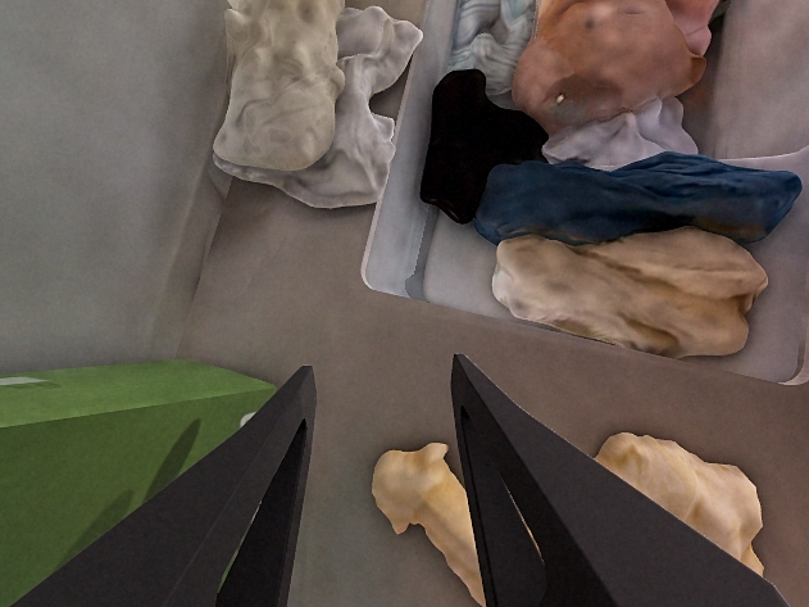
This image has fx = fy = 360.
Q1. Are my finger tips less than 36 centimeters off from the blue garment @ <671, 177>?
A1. yes

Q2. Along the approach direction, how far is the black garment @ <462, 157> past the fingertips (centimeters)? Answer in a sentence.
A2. The remaining forward travel before the fingers are even with the black garment @ <462, 157> is 32.5 centimeters.

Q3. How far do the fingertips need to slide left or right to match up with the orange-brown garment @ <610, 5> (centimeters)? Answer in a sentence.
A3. The lateral move that lines the hand up with the orange-brown garment @ <610, 5> is 23.3 centimeters to the right.

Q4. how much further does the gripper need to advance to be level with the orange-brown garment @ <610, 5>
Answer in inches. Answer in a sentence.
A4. Measured along the approach axis, the fingertips are short of the orange-brown garment @ <610, 5> by 14.1 inches.

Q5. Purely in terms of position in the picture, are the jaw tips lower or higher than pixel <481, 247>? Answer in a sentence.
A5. In the picture, the jaw tips appear lower than pixel <481, 247>.

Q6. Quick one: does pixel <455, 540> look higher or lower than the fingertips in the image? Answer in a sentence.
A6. Pixel <455, 540> is lower in the image.

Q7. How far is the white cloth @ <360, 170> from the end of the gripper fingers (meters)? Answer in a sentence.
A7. The distance from the fingertips to the white cloth @ <360, 170> is 0.214 meters.

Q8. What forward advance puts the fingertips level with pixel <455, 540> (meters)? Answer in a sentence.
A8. Depth-wise, along the approach, pixel <455, 540> lies in front of the fingers by 0.028 meters.

